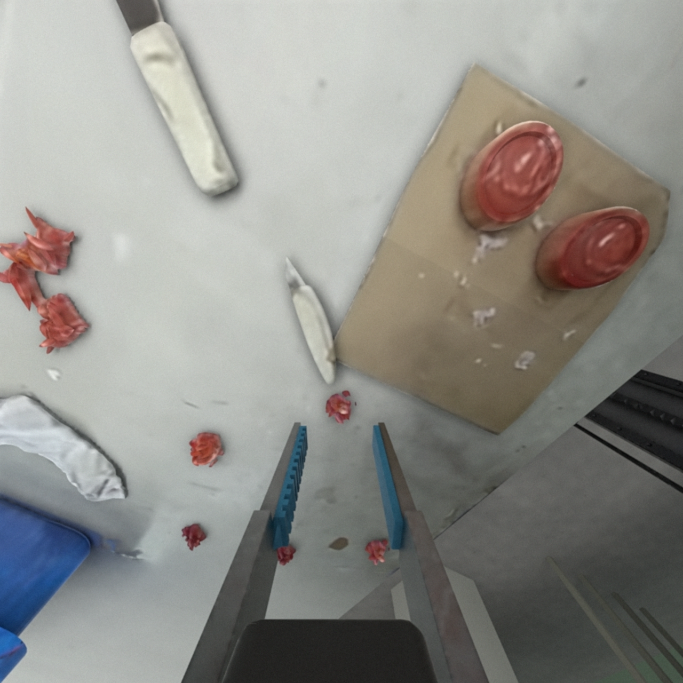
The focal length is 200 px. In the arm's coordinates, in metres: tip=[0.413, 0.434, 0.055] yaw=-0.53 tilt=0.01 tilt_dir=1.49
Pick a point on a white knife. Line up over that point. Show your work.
White knife: at (192, 116)
Going straight down, the gripper lands at: (339, 410)
Error right in the picture ~ -0.070 m
Error up in the picture ~ 0.163 m
Picture right, in the arm's axes = (cos(yaw), sin(yaw)) = (cos(-0.53), sin(-0.53)) = (0.863, -0.506)
Picture up, in the arm's axes = (-sin(yaw), cos(yaw)) = (0.506, 0.863)
Move = error right * picture right + error up * picture up = -0.070 * (0.863, -0.506) + 0.163 * (0.506, 0.863) = (0.022, 0.176) m
New position = tip + move = (0.413, 0.434) + (0.022, 0.176) = (0.435, 0.610) m
Length of the move = sqrt(0.022**2 + 0.176**2) = 0.177 m
Lined up already (within 0.02 m)? 0.177 >= 0.02, so no
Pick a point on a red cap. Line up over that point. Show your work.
Red cap: at (505, 191)
Going straight down, the gripper lands at: (339, 410)
Error right in the picture ~ 0.081 m
Error up in the picture ~ 0.129 m
Picture right, in the arm's axes = (cos(yaw), sin(yaw)) = (cos(-0.53), sin(-0.53)) = (0.863, -0.506)
Picture up, in the arm's axes = (-sin(yaw), cos(yaw)) = (0.506, 0.863)
Move = error right * picture right + error up * picture up = 0.081 * (0.863, -0.506) + 0.129 * (0.506, 0.863) = (0.135, 0.070) m
New position = tip + move = (0.413, 0.434) + (0.135, 0.070) = (0.548, 0.504) m
Length of the move = sqrt(0.135**2 + 0.070**2) = 0.152 m
Lined up already (within 0.02 m)? 0.152 >= 0.02, so no
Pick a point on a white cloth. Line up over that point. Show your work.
White cloth: at (49, 441)
Going straight down, the gripper lands at: (339, 410)
Error right in the picture ~ -0.215 m
Error up in the picture ~ -0.025 m
Picture right, in the arm's axes = (cos(yaw), sin(yaw)) = (cos(-0.53), sin(-0.53)) = (0.863, -0.506)
Picture up, in the arm's axes = (-sin(yaw), cos(yaw)) = (0.506, 0.863)
Move = error right * picture right + error up * picture up = -0.215 * (0.863, -0.506) + (-0.025) * (0.506, 0.863) = (-0.198, 0.087) m
New position = tip + move = (0.413, 0.434) + (-0.198, 0.087) = (0.215, 0.521) m
Length of the move = sqrt((-0.198)**2 + 0.087**2) = 0.216 m
Lined up already (within 0.02 m)? 0.216 >= 0.02, so no
